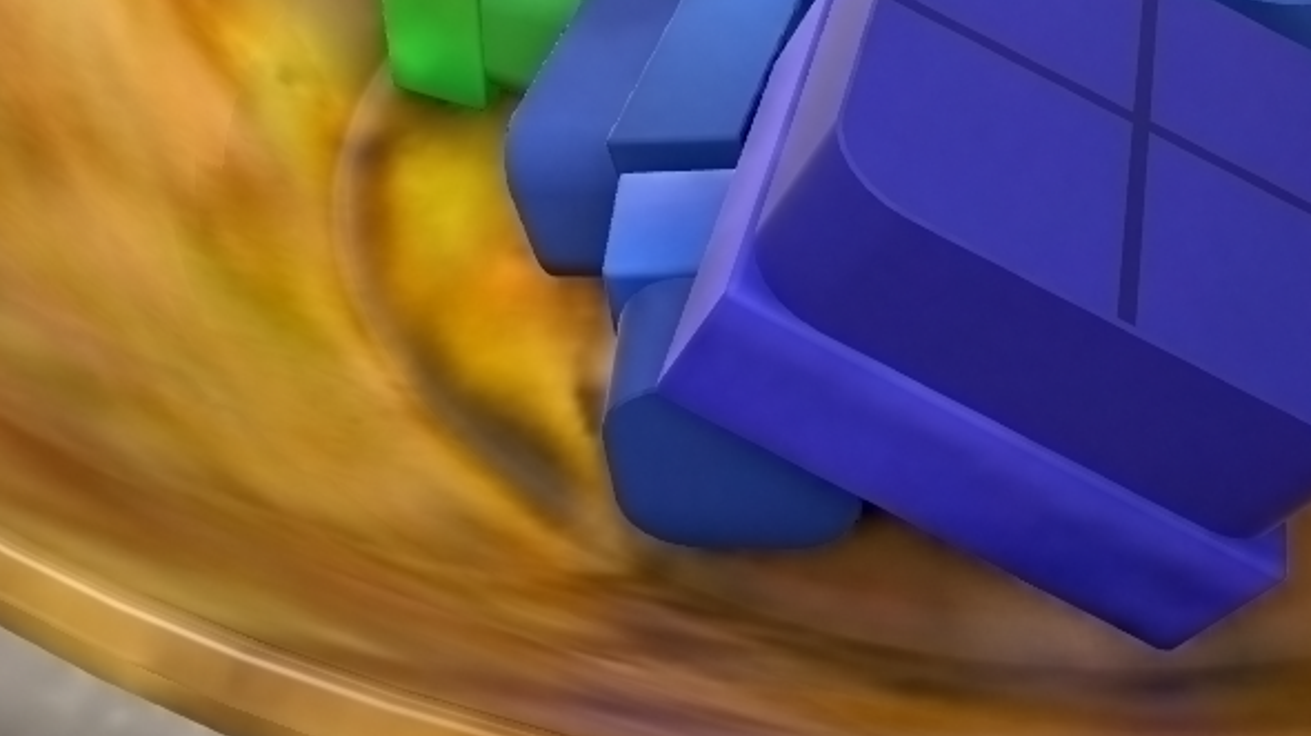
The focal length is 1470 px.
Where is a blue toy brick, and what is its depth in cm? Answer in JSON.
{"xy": [936, 203], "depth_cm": 13.3}
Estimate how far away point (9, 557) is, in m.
0.086
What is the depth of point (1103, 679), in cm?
15.5
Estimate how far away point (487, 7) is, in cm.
24.3
